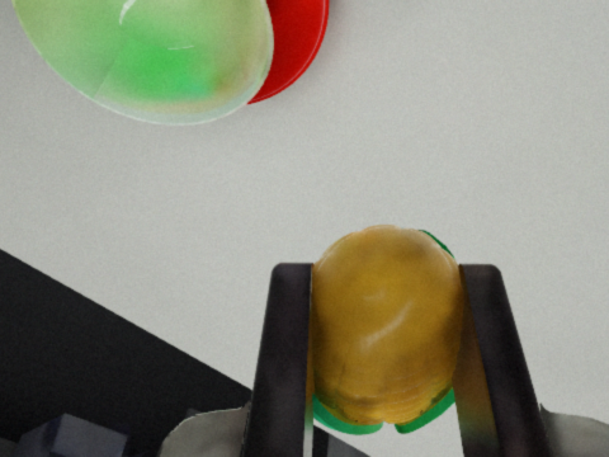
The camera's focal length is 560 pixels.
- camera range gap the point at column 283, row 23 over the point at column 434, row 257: 0.129 m
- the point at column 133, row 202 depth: 0.320 m
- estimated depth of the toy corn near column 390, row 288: 0.079 m
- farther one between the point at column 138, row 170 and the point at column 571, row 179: The point at column 138, row 170
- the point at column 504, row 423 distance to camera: 0.070 m
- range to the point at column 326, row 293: 0.085 m
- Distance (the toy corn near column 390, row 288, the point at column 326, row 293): 0.010 m
